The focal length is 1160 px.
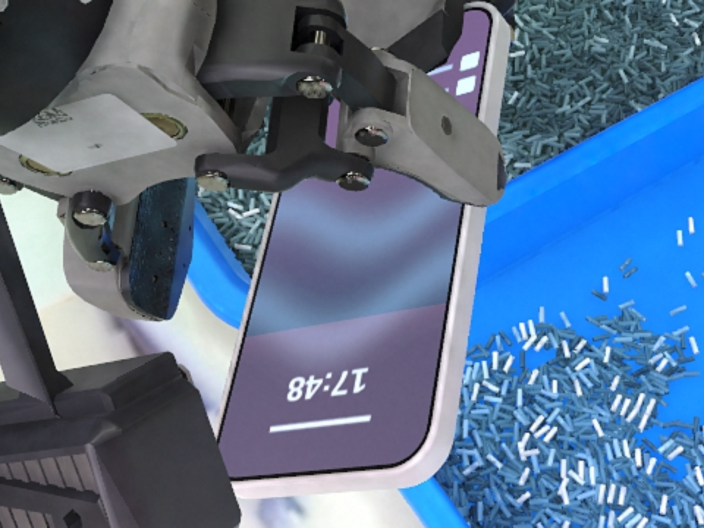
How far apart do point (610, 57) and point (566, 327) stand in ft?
0.558

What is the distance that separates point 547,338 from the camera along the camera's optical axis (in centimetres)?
57.0

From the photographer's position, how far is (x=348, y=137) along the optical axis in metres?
0.281

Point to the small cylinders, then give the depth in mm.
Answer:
[555,453], 539 mm

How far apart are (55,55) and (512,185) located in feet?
1.125

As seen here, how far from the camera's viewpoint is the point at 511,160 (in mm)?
622

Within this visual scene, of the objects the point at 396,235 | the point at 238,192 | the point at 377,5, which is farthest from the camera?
the point at 238,192

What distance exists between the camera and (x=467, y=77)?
36.8cm

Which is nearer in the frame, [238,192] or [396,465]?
[396,465]

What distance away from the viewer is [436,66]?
14.64 inches

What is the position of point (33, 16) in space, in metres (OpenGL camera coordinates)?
(-0.064, 0.050, -0.236)

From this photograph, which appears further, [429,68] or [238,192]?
[238,192]

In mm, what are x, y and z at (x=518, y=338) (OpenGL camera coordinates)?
(82, -36, -570)

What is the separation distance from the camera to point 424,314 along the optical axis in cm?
32.6

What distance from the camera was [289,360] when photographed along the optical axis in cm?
34.9

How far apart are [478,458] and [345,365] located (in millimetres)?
219

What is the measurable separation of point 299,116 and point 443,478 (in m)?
0.298

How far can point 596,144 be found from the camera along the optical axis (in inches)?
22.39
